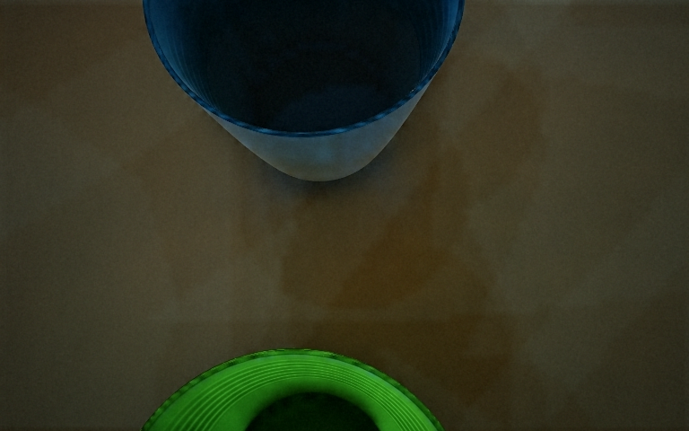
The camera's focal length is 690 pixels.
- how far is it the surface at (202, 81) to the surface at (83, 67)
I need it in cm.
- That's roughly 8 cm.
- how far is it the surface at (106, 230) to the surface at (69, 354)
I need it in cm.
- That's roughly 4 cm.
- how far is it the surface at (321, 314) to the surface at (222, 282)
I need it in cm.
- That's roughly 4 cm.
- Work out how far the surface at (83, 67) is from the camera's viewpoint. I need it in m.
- The surface at (83, 67) sits about 0.25 m away.
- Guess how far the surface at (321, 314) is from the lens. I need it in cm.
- It's 23 cm away.
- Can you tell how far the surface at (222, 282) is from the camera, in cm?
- The surface at (222, 282) sits about 24 cm away.
